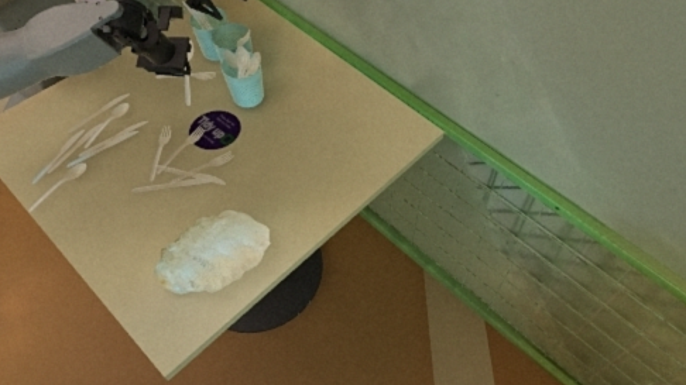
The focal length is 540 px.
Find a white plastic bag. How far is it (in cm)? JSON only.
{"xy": [212, 260], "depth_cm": 103.8}
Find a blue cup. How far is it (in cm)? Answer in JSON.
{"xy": [251, 93], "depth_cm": 129.6}
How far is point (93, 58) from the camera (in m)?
0.965
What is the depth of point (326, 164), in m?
1.249
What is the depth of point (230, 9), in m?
1.548
